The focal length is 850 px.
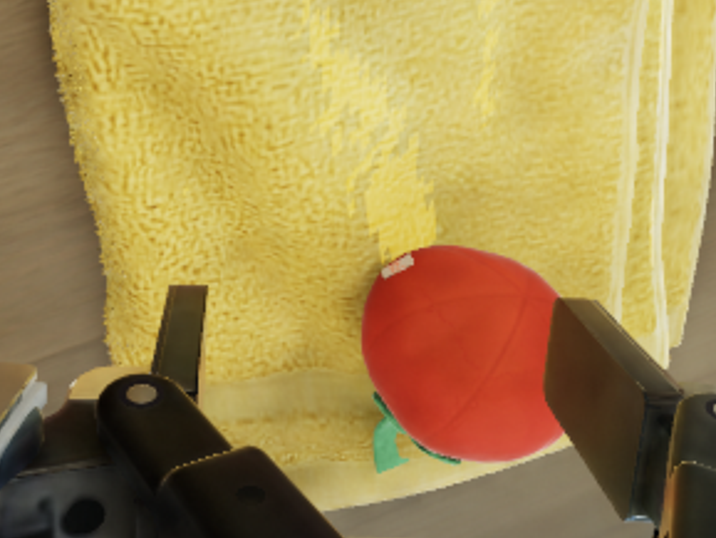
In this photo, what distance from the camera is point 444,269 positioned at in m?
0.208

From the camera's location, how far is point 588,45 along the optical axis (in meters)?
0.225

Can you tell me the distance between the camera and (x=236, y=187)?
21.1cm

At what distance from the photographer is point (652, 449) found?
0.136 meters

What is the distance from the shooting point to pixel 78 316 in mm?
236

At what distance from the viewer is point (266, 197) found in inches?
8.09

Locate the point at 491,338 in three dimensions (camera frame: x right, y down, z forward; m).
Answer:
(0.029, 0.014, 0.197)

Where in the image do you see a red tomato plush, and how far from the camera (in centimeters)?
(449,321), 19.9 centimeters

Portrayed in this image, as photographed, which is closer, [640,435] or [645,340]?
[640,435]

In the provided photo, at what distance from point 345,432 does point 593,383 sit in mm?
115

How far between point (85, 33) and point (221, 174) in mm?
49

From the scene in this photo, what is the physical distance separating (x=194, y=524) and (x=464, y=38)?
0.504ft

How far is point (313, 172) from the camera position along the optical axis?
0.203m

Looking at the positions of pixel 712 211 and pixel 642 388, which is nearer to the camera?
pixel 642 388

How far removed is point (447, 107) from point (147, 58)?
0.264 feet

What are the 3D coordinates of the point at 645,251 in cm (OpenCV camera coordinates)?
(8.5, -0.7, 27.2)

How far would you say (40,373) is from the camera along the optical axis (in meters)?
0.241
